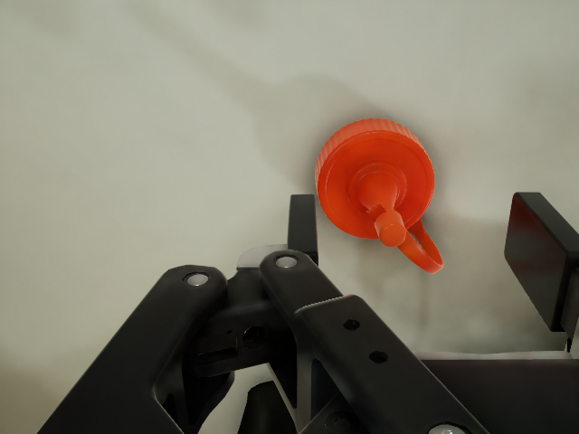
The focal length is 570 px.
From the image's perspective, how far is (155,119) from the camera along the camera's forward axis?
0.675 ft

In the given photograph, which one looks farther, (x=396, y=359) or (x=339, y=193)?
(x=339, y=193)

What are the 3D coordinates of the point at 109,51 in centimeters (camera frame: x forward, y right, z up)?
(19.6, -6.2, 5.7)

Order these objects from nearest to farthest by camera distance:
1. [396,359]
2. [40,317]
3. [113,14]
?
[396,359] < [113,14] < [40,317]

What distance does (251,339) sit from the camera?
0.400 ft

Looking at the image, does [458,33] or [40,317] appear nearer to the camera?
[458,33]

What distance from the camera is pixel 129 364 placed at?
0.304 feet

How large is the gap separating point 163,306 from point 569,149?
168 millimetres

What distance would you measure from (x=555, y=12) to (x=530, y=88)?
0.083 ft

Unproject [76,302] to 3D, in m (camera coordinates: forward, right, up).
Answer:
(0.239, -0.089, -0.036)

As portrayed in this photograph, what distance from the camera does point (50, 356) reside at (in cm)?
25.1

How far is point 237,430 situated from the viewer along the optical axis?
0.881 feet

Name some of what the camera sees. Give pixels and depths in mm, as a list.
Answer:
- orange cap (376, 165): 193 mm

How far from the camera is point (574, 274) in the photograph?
12.8 cm

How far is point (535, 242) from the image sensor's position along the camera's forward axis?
0.146m

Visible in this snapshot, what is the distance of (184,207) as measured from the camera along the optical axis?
0.220m

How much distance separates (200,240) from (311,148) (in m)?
0.058

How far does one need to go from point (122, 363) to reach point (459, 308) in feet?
0.579
